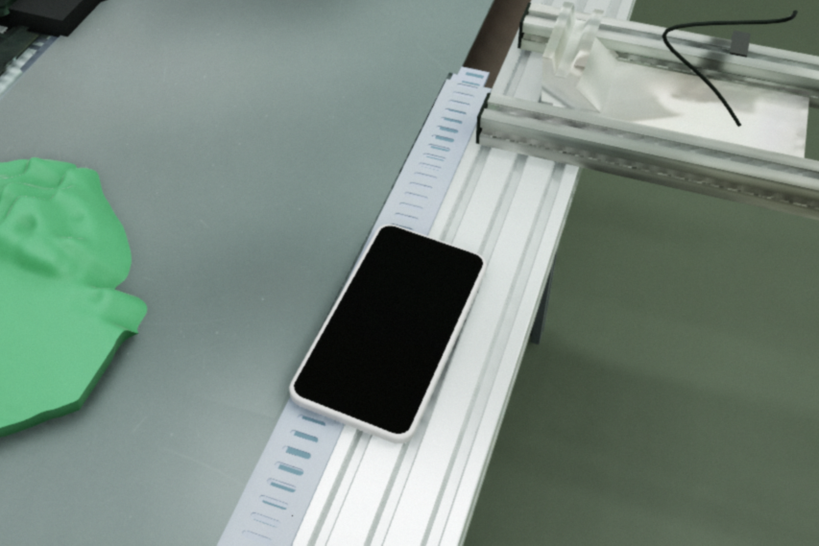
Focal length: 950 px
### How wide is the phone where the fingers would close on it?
8.2 cm

